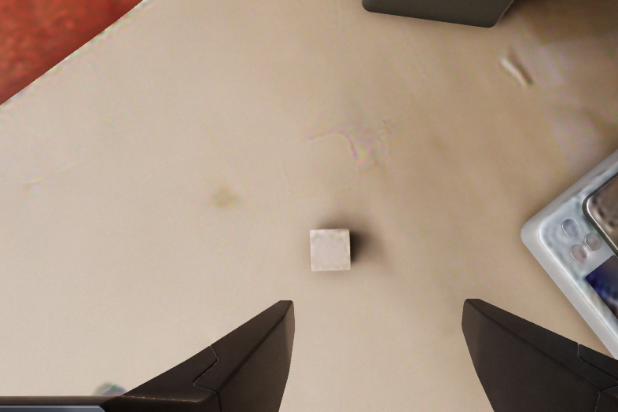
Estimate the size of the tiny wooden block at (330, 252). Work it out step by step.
Actual span ≈ 1.9 cm
Endpoints: (329, 228), (331, 270)
Span in pixels = sqrt((331 - 329)^2 + (270 - 228)^2) = 42 px
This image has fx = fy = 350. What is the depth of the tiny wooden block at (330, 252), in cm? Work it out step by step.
Depth = focal length * actual span / span in pixels = 350 * 1.9 / 42 = 15.8 cm
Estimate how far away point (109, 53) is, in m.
0.178
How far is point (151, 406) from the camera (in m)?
0.042
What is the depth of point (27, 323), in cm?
18.3
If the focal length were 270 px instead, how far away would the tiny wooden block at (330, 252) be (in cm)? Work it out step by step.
Depth = focal length * actual span / span in pixels = 270 * 1.9 / 42 = 12.2 cm
